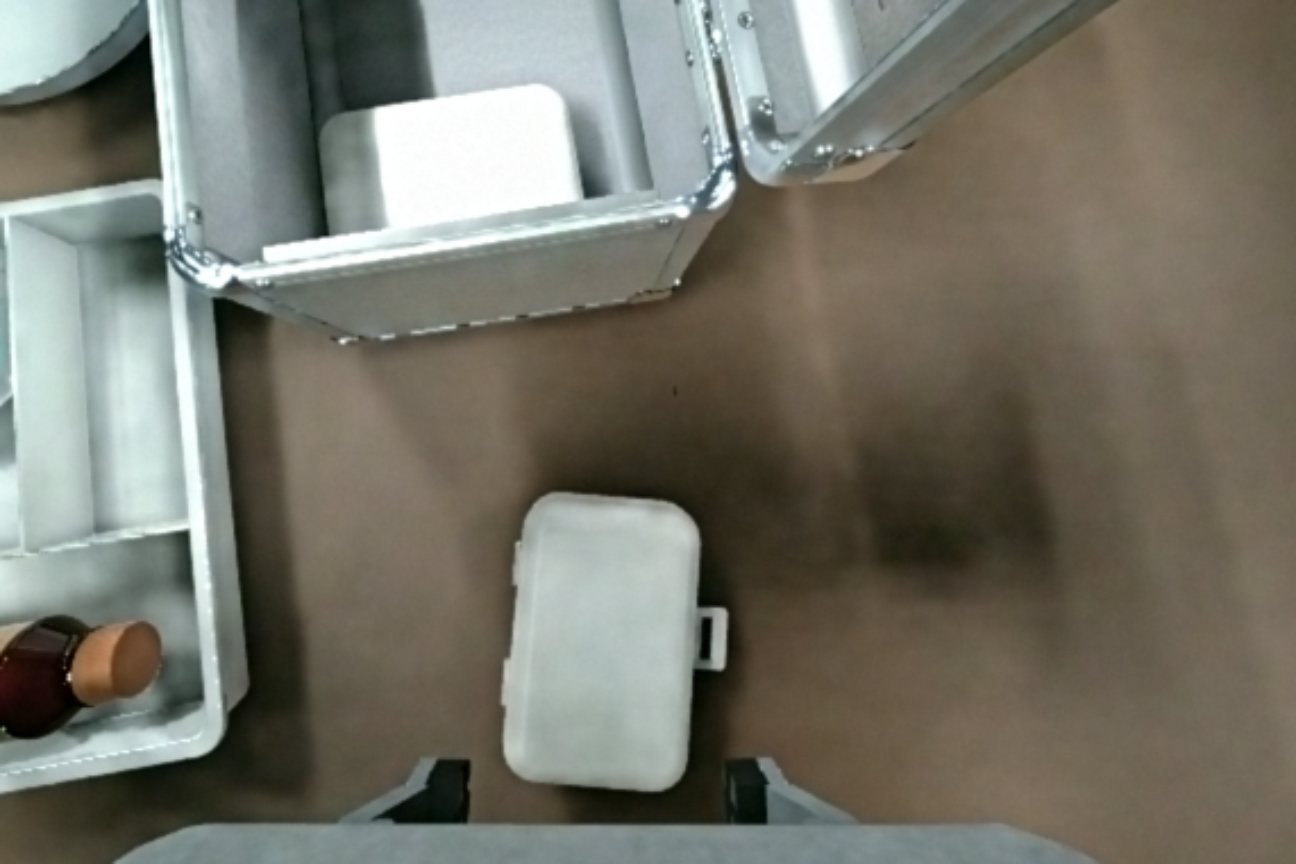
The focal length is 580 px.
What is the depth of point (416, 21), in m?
0.294
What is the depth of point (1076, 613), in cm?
26.9
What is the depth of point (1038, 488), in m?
0.276
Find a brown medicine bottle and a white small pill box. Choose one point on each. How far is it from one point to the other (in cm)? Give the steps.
Brown medicine bottle: at (23, 699), depth ≈ 21.7 cm
White small pill box: at (595, 699), depth ≈ 22.5 cm
Difference in the image plane ≈ 21.3 cm
Depth difference = 22.5 - 21.7 = 0.8 cm
Total distance = sqrt(difference in the image plane^2 + depth difference^2) = sqrt(21.3^2 + 0.8^2) = 21.3 cm
